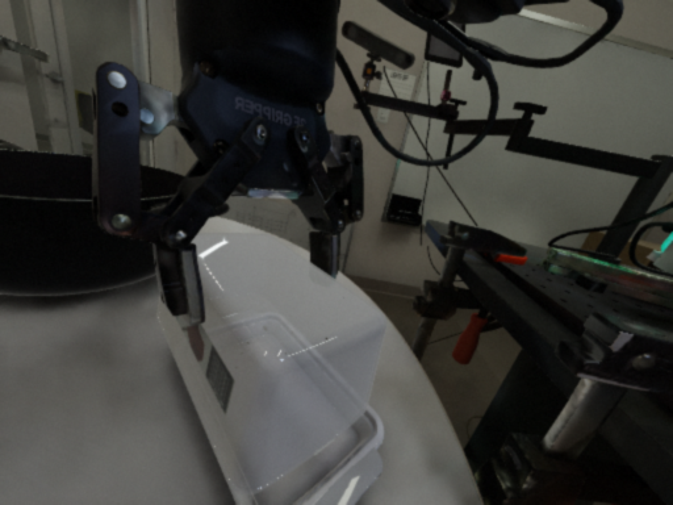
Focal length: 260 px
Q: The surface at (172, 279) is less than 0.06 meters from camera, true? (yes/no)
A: no
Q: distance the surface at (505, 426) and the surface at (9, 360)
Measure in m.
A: 0.458 meters
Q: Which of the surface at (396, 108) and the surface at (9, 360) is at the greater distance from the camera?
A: the surface at (396, 108)
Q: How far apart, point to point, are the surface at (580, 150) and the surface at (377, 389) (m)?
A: 0.541 meters
